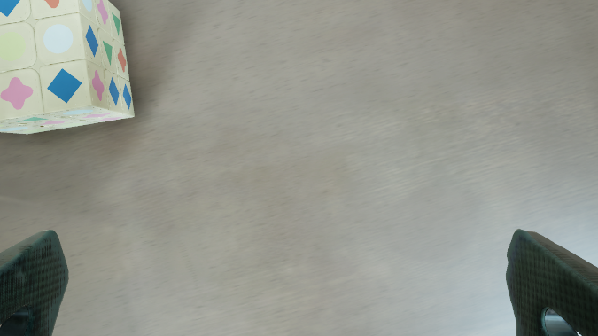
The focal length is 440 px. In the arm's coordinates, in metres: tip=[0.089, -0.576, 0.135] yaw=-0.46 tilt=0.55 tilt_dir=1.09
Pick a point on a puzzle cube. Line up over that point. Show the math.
Puzzle cube: at (33, 24)
Where the gripper would land: (273, 200)
Gap right in the image ≈ -0.096 m
Gap up in the image ≈ 0.073 m
Image right, in the arm's axes = (cos(yaw), sin(yaw)) = (cos(-0.46), sin(-0.46)) = (0.896, -0.444)
Image up, in the arm's axes = (-sin(yaw), cos(yaw)) = (0.444, 0.896)
Move = gap right · image right + gap up · image up = -0.096 · (0.896, -0.444) + 0.073 · (0.444, 0.896) = (-0.054, 0.108) m
Goal = tip + move = (0.089, -0.576) + (-0.054, 0.108) = (0.035, -0.468) m
Length of the move = √((-0.054)² + 0.108²) = 0.121 m
Lined up before moving (within 0.02 m)? 0.121 ≥ 0.02, so no
